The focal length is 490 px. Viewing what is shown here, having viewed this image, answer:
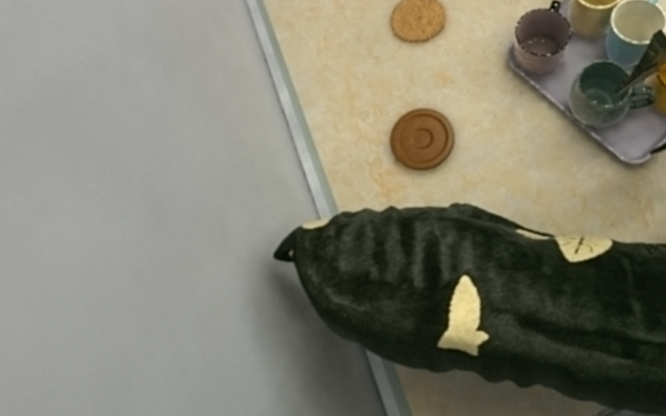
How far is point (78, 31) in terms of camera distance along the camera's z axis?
42.1 centimetres

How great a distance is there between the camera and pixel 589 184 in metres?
0.716

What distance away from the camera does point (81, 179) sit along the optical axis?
0.362m

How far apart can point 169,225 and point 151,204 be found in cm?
2.3

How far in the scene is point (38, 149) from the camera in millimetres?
338

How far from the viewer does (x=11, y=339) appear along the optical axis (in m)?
0.280

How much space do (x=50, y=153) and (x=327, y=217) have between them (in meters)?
0.539

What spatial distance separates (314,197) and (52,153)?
1.783 ft

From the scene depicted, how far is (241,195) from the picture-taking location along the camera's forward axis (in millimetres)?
593

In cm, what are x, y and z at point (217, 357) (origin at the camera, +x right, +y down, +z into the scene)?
(-7.7, 10.6, 42.8)

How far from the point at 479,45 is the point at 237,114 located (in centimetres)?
44.2

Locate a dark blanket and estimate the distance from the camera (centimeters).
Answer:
[362, 288], 45.7 centimeters

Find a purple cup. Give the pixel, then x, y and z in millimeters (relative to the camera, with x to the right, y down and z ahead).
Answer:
(550, 31), at (375, -305, 752)

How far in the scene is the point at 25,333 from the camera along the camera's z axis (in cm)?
28.7

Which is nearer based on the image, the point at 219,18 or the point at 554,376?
the point at 554,376

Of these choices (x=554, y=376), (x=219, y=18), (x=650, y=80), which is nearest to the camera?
(x=554, y=376)

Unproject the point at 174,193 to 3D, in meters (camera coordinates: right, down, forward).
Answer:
(-0.124, -0.019, 0.461)

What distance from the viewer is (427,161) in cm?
80.3

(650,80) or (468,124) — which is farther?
(468,124)

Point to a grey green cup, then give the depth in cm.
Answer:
(602,108), 65.1 cm
